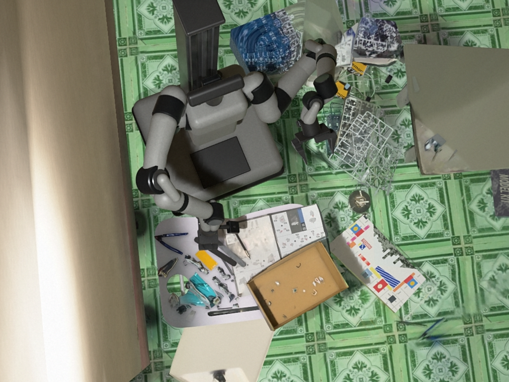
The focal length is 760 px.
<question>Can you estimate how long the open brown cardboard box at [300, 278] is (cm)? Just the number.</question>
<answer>32</answer>
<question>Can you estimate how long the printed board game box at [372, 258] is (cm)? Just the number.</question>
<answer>37</answer>
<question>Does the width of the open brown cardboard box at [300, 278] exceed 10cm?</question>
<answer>Yes</answer>
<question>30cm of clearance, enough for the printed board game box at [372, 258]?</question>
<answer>Yes</answer>
